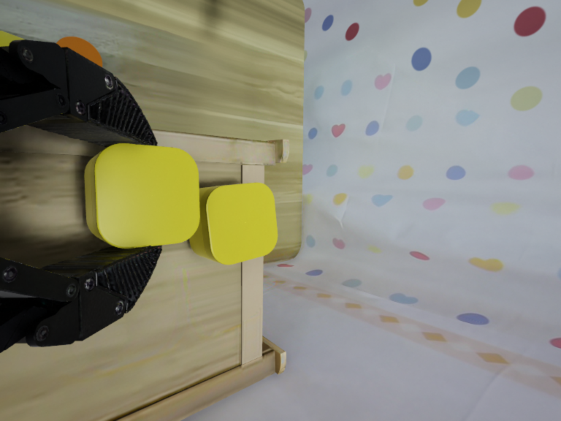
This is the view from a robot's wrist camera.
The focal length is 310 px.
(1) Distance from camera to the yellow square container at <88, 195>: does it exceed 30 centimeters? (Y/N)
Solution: N
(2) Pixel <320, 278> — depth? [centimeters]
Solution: 52.5 centimeters
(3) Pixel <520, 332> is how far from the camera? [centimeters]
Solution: 31.3 centimeters
